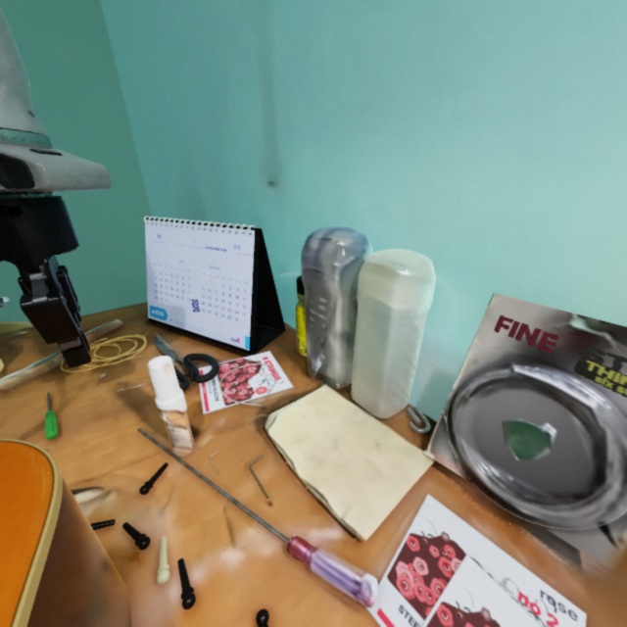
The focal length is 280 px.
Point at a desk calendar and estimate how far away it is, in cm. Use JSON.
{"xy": [206, 301], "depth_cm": 44.6}
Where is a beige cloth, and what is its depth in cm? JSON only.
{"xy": [348, 477], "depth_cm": 23.6}
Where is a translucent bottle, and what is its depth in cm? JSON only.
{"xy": [381, 288], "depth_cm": 24.7}
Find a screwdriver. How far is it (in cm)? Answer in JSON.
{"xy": [358, 580], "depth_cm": 17.0}
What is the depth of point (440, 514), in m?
0.21
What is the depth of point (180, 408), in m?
0.24
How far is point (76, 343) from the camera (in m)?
0.30
